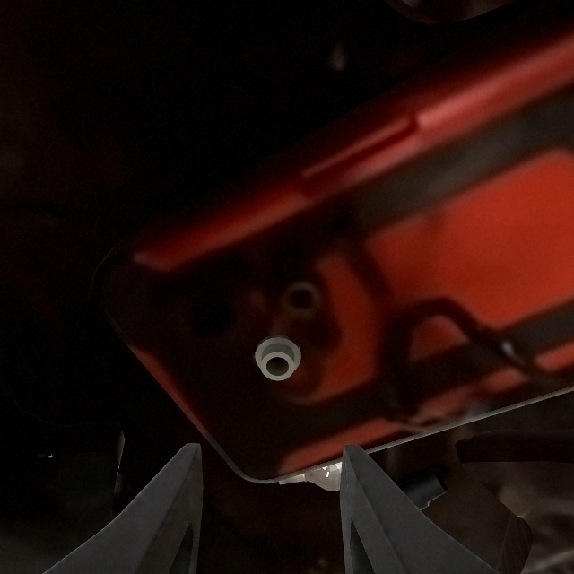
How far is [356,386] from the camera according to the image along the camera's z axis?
155 millimetres

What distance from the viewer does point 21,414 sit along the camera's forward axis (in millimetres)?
162

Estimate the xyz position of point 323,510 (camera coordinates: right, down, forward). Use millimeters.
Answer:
(16, 98, 242)

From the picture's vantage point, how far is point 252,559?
10.02 inches

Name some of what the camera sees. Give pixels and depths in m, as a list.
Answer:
- small bushing (284, 345): 0.147 m

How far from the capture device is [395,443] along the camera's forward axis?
165 millimetres

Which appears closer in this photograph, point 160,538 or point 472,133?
point 160,538

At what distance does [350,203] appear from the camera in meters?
0.13

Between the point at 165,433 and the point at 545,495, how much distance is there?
0.14 metres

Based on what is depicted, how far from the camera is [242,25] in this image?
0.16 metres

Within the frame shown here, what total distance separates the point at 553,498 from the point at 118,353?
0.15 meters

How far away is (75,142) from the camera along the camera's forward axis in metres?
0.17

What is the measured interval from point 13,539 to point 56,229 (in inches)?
3.76

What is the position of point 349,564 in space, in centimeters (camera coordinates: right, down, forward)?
(1.1, 5.1, 10.2)

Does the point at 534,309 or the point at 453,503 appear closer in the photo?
the point at 534,309

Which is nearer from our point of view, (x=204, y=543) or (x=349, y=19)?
(x=349, y=19)

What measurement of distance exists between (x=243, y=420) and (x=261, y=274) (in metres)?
0.05

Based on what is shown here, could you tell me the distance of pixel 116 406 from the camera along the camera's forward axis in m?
0.22
